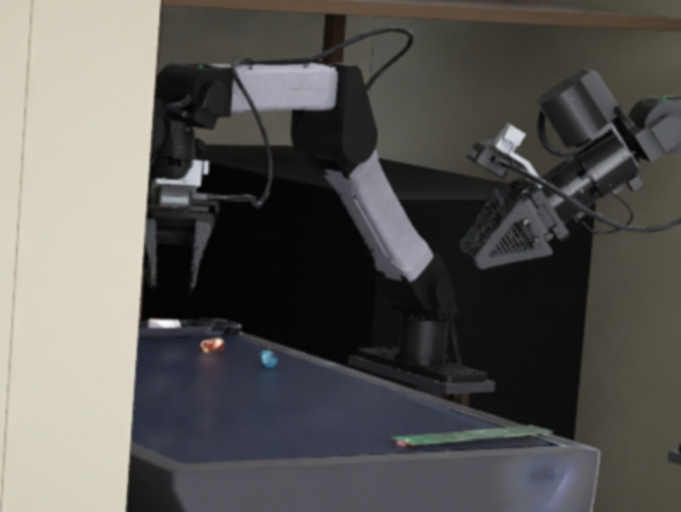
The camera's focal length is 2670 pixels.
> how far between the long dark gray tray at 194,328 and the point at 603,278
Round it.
Approximately 1.9 meters.
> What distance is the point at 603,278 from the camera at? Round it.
Approximately 4.8 meters.
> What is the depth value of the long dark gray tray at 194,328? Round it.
Maybe 3.0 meters.
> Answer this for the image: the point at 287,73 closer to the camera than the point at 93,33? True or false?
False.
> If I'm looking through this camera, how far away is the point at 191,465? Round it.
About 2.4 meters.
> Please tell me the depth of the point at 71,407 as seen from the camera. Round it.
Its depth is about 2.2 meters.
